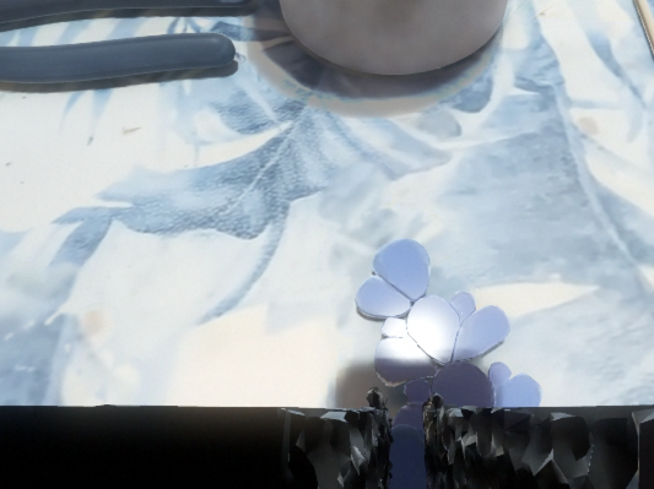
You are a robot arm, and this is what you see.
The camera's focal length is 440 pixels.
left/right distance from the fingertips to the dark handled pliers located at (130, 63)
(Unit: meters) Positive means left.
0.103
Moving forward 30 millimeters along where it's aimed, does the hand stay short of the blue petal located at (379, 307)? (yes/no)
yes
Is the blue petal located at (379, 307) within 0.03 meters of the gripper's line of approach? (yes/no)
yes
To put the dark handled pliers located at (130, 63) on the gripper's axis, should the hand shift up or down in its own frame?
up
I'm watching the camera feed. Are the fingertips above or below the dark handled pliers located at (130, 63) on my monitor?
below
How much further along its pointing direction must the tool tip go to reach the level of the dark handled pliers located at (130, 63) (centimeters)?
9.0
